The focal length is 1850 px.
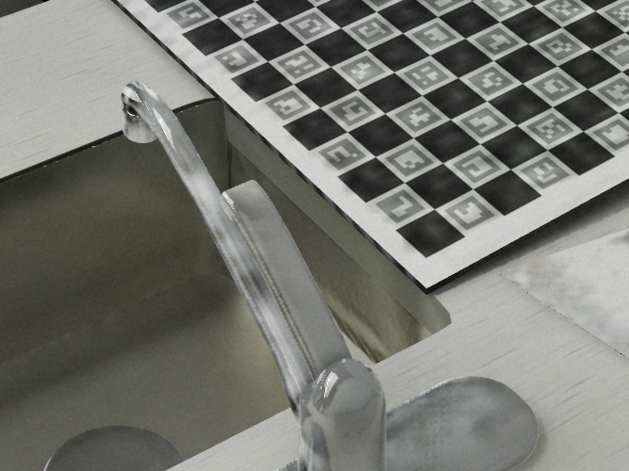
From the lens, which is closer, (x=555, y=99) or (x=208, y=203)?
(x=208, y=203)

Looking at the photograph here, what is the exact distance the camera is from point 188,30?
4.114 feet

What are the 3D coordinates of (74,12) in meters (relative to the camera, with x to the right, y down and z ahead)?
(-0.165, -0.154, 1.279)

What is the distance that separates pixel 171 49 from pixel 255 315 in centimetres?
34.9

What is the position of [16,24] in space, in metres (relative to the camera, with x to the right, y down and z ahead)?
(-0.204, -0.145, 1.268)

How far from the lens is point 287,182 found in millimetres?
1178

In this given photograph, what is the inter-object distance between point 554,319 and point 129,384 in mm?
308

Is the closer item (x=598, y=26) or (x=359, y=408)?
(x=359, y=408)

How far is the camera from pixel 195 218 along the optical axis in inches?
49.86

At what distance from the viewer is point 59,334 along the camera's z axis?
1.241 m

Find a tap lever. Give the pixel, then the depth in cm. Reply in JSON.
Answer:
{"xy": [266, 219], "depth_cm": 90.8}

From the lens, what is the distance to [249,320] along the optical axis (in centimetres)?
126.3

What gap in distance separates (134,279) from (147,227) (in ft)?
0.134

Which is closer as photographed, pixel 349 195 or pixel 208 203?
pixel 208 203

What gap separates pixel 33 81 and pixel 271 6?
0.567ft

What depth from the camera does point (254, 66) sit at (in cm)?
122.4

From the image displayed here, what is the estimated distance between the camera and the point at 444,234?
1.104 metres

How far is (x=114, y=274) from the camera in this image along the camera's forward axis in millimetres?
1251
